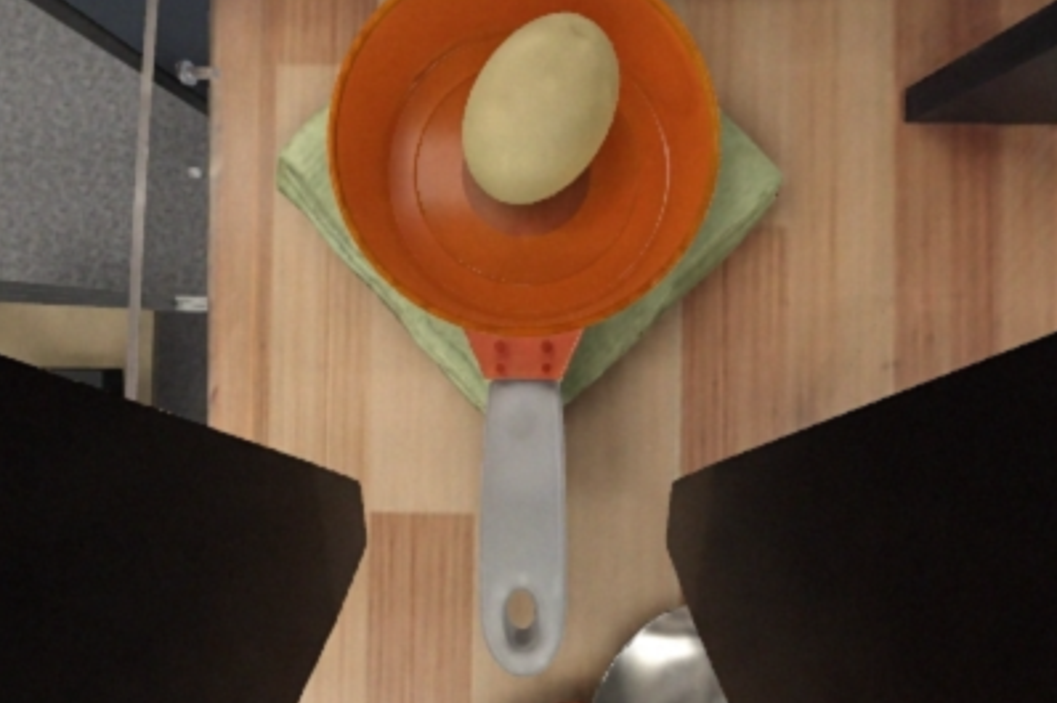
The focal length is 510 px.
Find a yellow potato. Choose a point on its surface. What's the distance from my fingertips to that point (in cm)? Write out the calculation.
Where the fingertips would meet: pixel (516, 510), depth: about 7.8 cm
Yellow potato: pixel (537, 96), depth: about 11.0 cm
Ahead = object depth - fingertip depth = 11.0 - 7.8 = 3.2 cm
Right of the fingertips: about 0.4 cm
Down from the fingertips: about -7.6 cm
Total distance = sqrt(ahead^2 + right^2 + down^2) = sqrt(3.2^2 + 0.4^2 + (-7.6)^2) = 8.3 cm
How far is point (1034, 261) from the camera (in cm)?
14.8
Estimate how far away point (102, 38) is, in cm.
27.7
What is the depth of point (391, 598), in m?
0.150
